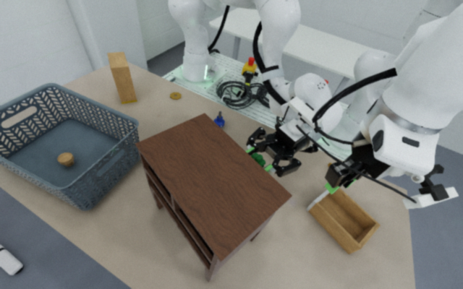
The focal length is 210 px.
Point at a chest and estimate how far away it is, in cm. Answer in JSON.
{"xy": [195, 192], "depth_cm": 31.6}
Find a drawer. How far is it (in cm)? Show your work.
Location: (350, 229)
Edge pixels: (328, 233), (357, 204)
Size in the image = √((357 − 328)² + (233 − 204)²) = 41 px
Physical size ≈ 10.8 cm
Depth = focal length × physical size / size in the image = 210 × 10.8 / 41 = 55.3 cm
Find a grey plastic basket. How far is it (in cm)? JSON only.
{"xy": [87, 146], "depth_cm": 61.3}
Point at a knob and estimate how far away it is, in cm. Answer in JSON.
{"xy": [66, 156], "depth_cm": 54.7}
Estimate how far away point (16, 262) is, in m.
1.105
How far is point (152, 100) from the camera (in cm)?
79.1
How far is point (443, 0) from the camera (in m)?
0.554
